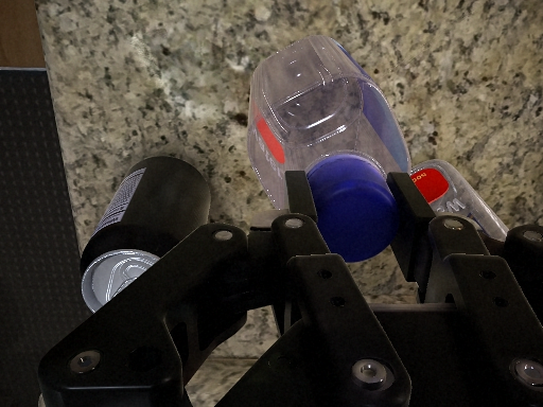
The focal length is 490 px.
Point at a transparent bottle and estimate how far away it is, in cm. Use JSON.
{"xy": [292, 94], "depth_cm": 19.3}
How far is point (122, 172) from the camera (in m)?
0.364
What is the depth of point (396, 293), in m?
0.426
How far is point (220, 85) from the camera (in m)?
0.335
